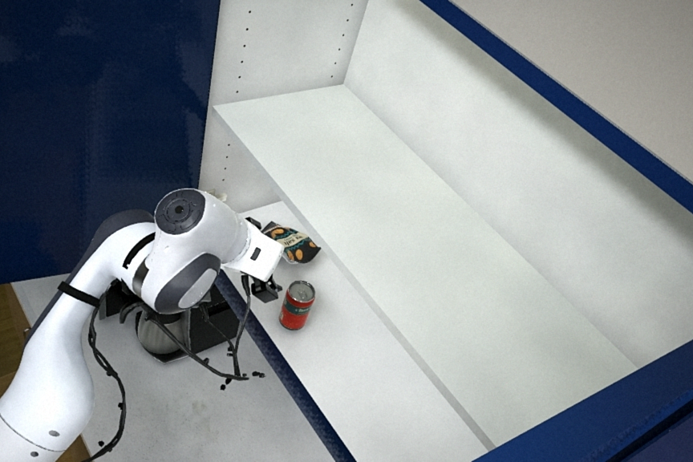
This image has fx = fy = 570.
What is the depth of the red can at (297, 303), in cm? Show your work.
True span ≈ 10.9 cm
Endpoints: (288, 330), (305, 280)
Span in pixels = √((305 - 288)² + (330 - 280)²) = 53 px
Distance from the camera = focal length × true span / span in pixels = 570 × 10.9 / 53 = 117.2 cm
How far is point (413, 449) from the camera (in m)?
1.056
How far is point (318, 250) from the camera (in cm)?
127.2
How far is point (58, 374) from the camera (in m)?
0.749
